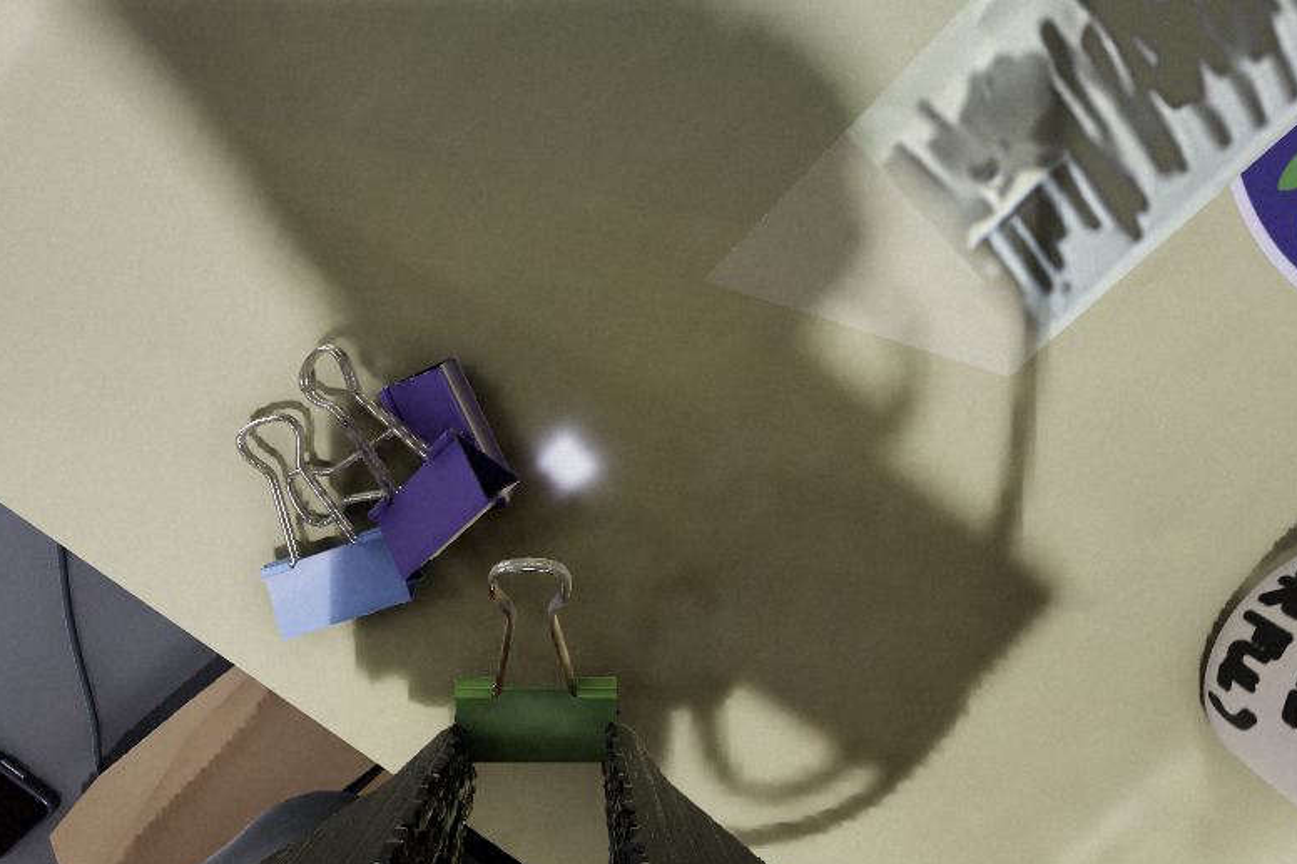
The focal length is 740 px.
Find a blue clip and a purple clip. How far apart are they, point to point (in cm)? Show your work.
Blue clip: at (308, 607), depth ≈ 16.8 cm
Purple clip: at (442, 480), depth ≈ 14.9 cm
Difference across the image ≈ 4.4 cm
Depth difference = 16.8 - 14.9 = 1.9 cm
Total distance = √(difference across the image² + depth difference²) = √(4.4² + 1.9²) = 4.8 cm
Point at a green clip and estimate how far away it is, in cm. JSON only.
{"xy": [560, 739], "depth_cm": 14.8}
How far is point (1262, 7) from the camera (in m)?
0.136
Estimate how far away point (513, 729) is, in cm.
14.8
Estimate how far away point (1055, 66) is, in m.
0.139
